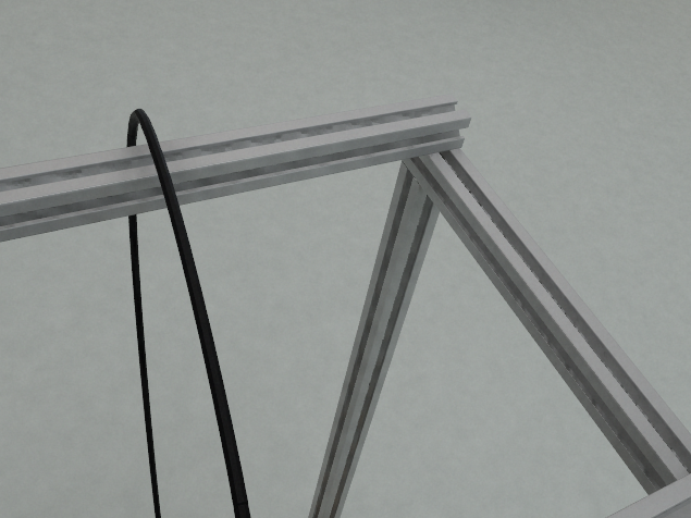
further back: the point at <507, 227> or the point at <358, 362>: the point at <358, 362>
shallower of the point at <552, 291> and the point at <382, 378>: the point at <552, 291>
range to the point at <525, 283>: 33.9 centimeters
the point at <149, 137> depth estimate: 30.3 centimeters
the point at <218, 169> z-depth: 33.2 centimeters
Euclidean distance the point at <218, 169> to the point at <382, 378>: 25.4 centimeters
